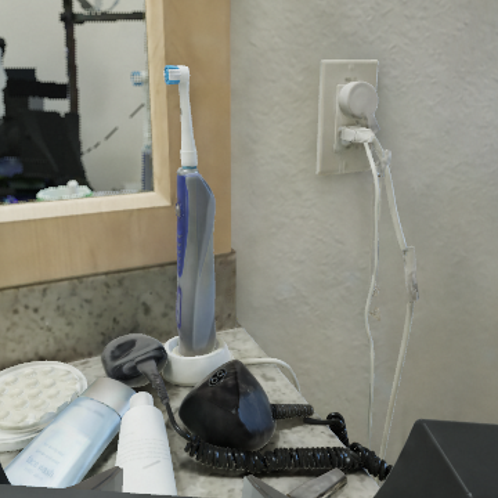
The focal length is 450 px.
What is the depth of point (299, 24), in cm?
42.4
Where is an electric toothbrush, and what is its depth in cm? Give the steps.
Location: (195, 289)
Endpoints: (177, 262), (214, 262)
Size in the image = 214 - 177 = 37 px
Physical size ≈ 2.9 cm
Distance from the camera = focal length × physical size / size in the image = 450 × 2.9 / 37 = 35.3 cm
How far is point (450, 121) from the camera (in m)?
0.515
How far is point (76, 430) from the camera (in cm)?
29.4
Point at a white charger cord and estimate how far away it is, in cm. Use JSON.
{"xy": [361, 132], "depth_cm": 43.3}
